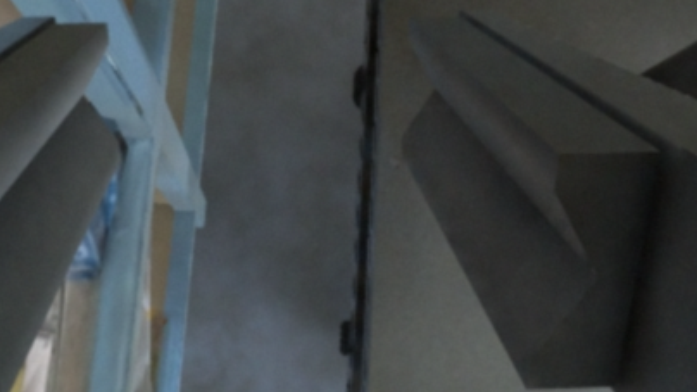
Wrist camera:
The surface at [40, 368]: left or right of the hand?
Left.
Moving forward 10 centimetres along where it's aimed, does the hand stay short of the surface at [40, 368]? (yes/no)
Yes.
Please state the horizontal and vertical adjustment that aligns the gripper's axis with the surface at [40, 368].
Left: 13.7 centimetres and down: 25.3 centimetres.
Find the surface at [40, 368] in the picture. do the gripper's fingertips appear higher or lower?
Higher.
